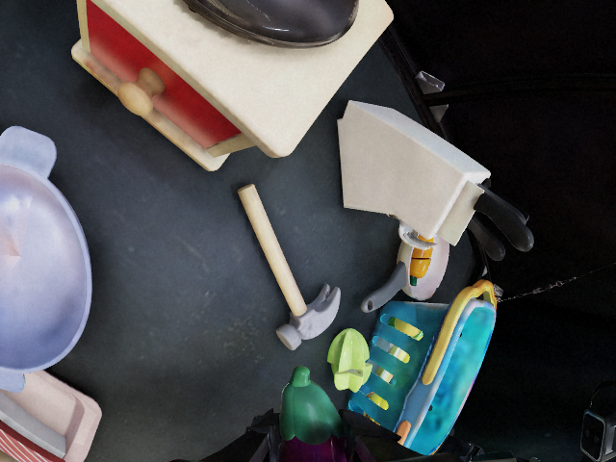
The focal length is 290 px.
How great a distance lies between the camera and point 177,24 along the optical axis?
3.29 inches

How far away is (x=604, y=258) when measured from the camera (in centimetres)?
32.5

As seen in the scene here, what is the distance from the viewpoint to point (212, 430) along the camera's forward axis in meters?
0.23

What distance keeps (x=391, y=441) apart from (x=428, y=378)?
20.3cm

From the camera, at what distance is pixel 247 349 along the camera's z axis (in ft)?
0.82

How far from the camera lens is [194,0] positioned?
0.08 m

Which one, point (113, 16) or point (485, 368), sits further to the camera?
point (485, 368)

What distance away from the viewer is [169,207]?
0.20m

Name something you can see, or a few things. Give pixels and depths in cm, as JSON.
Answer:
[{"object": "black knife handle", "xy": [498, 248], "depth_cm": 21.8}, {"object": "hammer", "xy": [314, 315], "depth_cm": 26.0}, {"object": "blue basket", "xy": [409, 408], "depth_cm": 24.8}]

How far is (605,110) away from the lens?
182 millimetres

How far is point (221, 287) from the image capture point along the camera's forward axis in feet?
0.75

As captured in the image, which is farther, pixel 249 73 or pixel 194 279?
pixel 194 279

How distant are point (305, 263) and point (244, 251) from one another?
0.07 metres

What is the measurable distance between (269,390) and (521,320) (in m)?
0.69

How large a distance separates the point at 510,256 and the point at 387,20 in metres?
0.58

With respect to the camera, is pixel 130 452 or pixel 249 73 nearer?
pixel 249 73

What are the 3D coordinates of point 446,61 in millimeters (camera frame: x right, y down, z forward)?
(177, -218, 294)

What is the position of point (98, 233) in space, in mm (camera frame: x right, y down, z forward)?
(-147, 2, 164)
